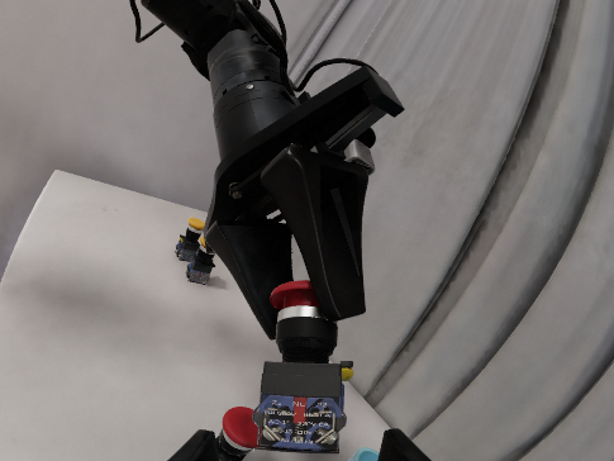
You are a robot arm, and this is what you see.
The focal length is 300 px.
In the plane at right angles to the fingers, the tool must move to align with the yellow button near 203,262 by sixteen centimetres to the left and zero centimetres up.
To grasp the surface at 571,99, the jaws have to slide right.
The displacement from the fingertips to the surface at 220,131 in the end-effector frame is five centimetres to the left, thirteen centimetres up and nine centimetres forward.
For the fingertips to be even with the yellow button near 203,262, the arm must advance thirty-nine centimetres.
